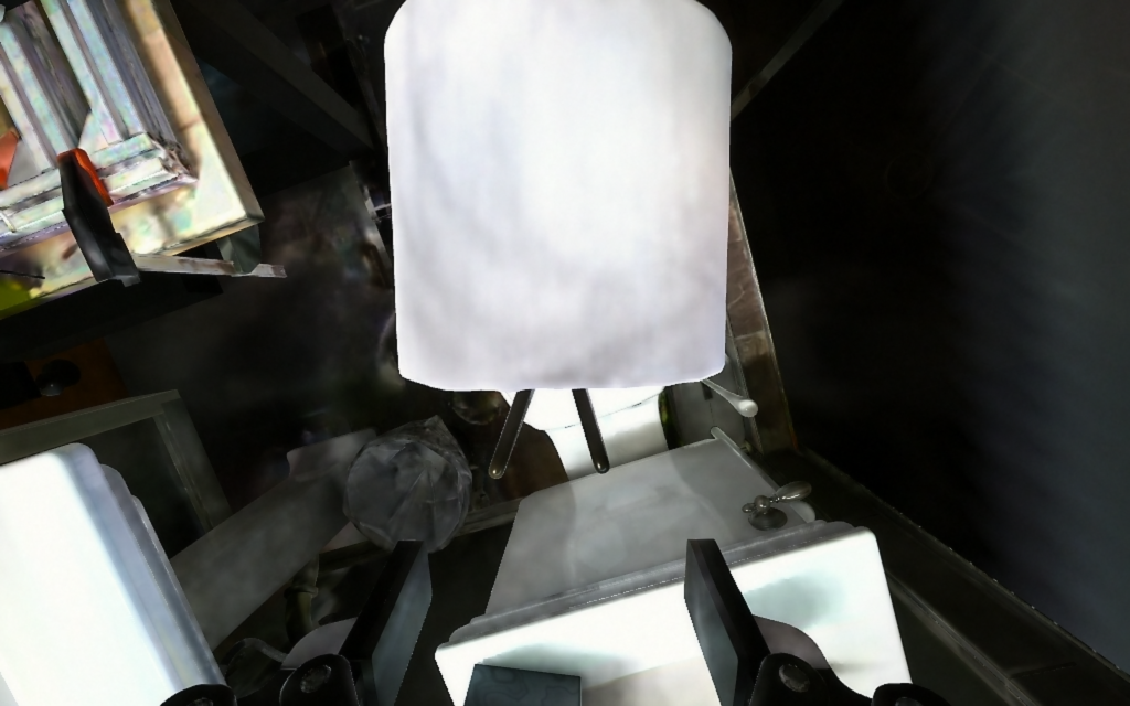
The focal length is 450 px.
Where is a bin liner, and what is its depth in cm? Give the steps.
Pixel: (438, 481)
Opposite edges: (378, 436), (441, 550)
Size in the image = √((441 - 378)² + (550 - 436)²) = 130 px
Actual size ≈ 29.1 cm
Depth = focal length · actual size / size in the image = 450 · 29.1 / 130 = 100.7 cm
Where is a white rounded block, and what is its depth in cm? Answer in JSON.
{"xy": [626, 221], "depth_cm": 12.3}
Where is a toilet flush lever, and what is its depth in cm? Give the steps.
Pixel: (791, 493)
Opposite edges: (741, 509), (810, 486)
Size in the image = √((810 - 741)² + (509 - 486)²) = 73 px
Actual size ≈ 8.4 cm
Depth = focal length · actual size / size in the image = 450 · 8.4 / 73 = 51.8 cm
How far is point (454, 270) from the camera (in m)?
0.125
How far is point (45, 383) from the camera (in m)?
1.122
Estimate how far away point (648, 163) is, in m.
0.124
